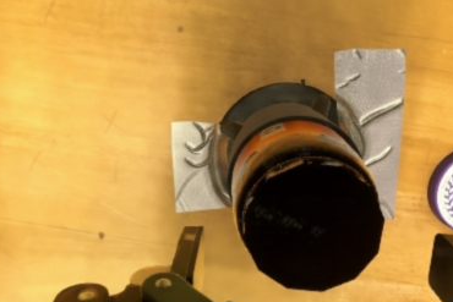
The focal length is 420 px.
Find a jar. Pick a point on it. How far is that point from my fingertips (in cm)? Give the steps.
Where the fingertips would meet: at (309, 237), depth ≈ 16.9 cm
Jar: at (300, 170), depth ≈ 18.1 cm
Forward = object depth - fingertip depth = 18.1 - 16.9 = 1.2 cm
Right of the fingertips ≈ -0.1 cm
Down from the fingertips ≈ -2.7 cm
Straight-line distance = √(forward² + right² + down²) = √(1.2² + (-0.1)² + (-2.7)²) = 3.0 cm
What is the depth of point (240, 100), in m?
0.298
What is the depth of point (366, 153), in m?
0.306
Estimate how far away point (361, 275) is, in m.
0.331
